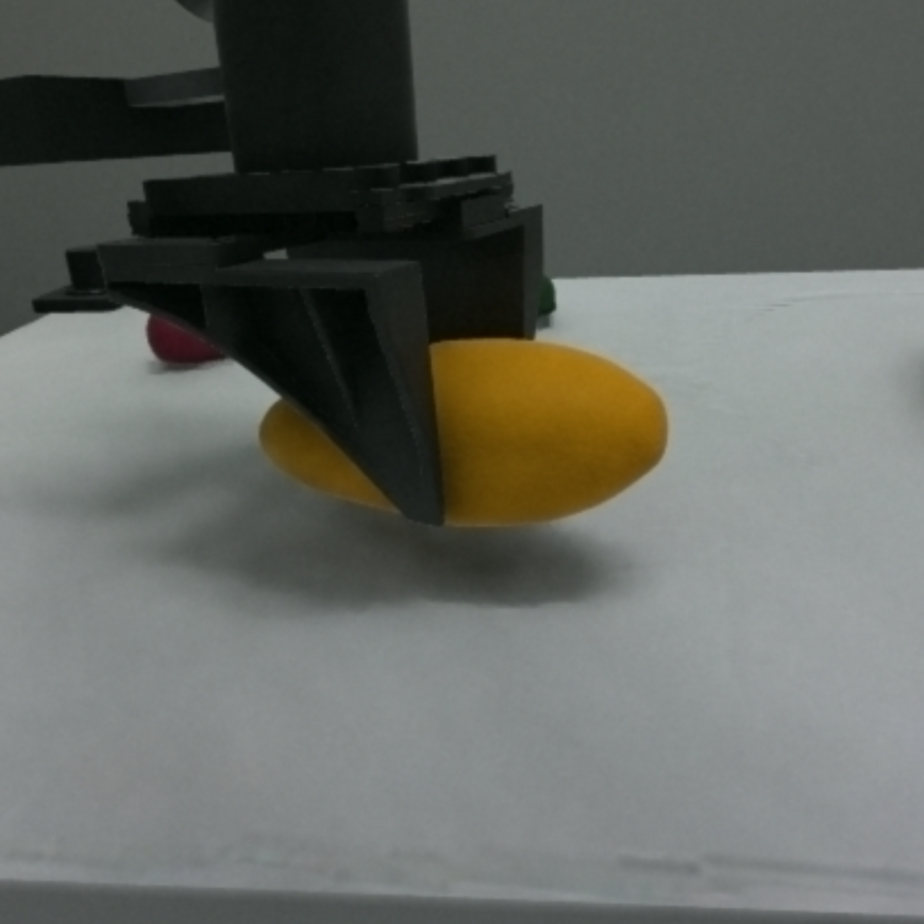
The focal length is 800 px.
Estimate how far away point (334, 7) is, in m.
0.211
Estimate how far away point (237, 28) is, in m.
0.216
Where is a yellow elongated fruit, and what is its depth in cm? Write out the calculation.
Position in the image: (505, 418)
Edge pixels: (438, 437), (667, 416)
Size in the image = √((667 - 438)² + (437 - 416)²) = 230 px
True size ≈ 6.5 cm
Distance = focal length · true size / size in the image = 800 · 6.5 / 230 = 22.6 cm
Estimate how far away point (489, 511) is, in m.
0.234
